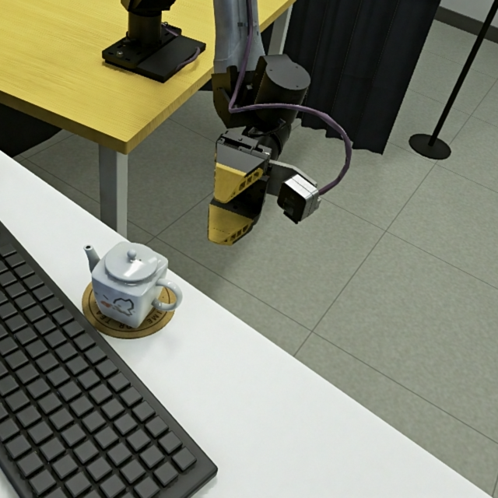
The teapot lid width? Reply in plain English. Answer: The teapot lid is roughly 5.1 cm across.
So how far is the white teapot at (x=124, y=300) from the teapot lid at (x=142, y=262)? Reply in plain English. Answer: Straight-line distance, the white teapot at (x=124, y=300) to the teapot lid at (x=142, y=262): 4.1 cm.
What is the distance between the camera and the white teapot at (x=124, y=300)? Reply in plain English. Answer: Looking through the camera, the white teapot at (x=124, y=300) is about 52.8 cm away.
